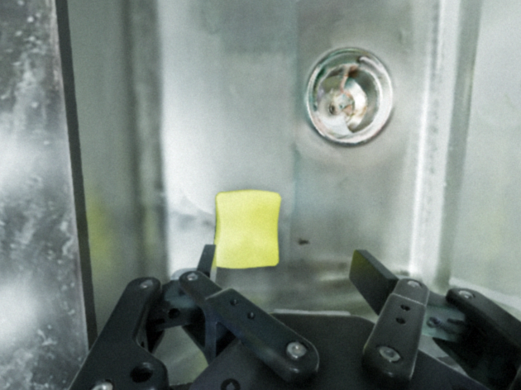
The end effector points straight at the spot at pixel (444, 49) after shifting 21.9 cm right and 17.6 cm up.
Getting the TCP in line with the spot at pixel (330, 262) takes 9.4 cm right and 8.4 cm down.
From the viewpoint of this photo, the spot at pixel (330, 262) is 32.9 cm away.
